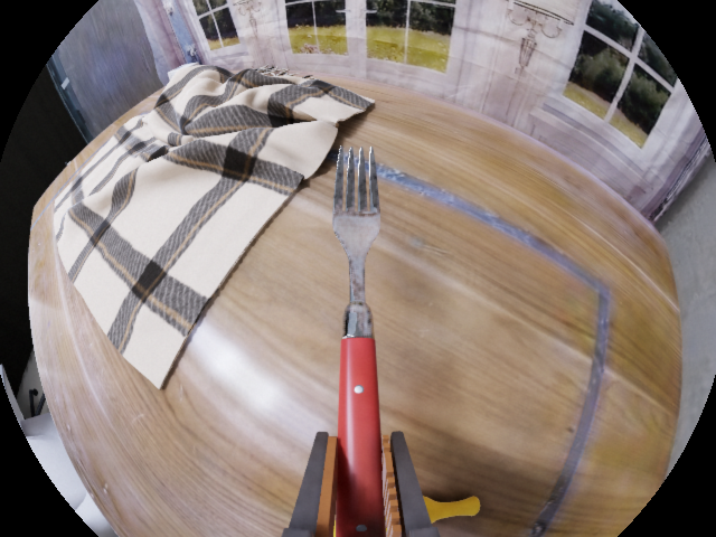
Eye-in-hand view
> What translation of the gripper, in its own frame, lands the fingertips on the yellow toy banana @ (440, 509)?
right 0.048 m, down 0.082 m and forward 0.011 m
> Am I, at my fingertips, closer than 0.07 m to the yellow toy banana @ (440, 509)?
nope
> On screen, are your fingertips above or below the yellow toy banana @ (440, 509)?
above
